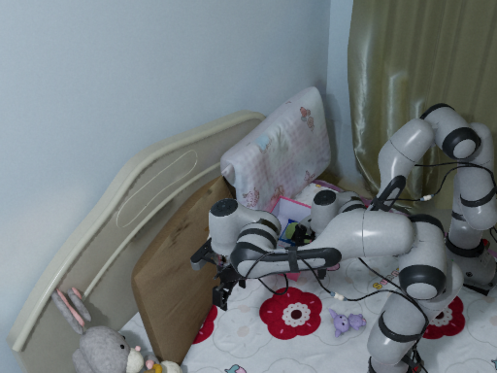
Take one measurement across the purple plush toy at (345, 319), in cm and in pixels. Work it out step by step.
Physical size ≈ 11.1 cm
Opposite edges: (333, 322), (363, 316)
Apparent size = √((363 − 333)² + (322 − 316)²) = 31 px
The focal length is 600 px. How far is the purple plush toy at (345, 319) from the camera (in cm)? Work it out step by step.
Depth = focal length × physical size ÷ apparent size = 600 × 11.1 ÷ 31 = 214.8 cm
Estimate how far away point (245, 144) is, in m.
2.249
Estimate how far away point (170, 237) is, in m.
1.973
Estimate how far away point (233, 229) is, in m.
1.456
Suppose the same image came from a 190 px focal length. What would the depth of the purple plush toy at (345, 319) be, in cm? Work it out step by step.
Depth = focal length × physical size ÷ apparent size = 190 × 11.1 ÷ 31 = 68.0 cm
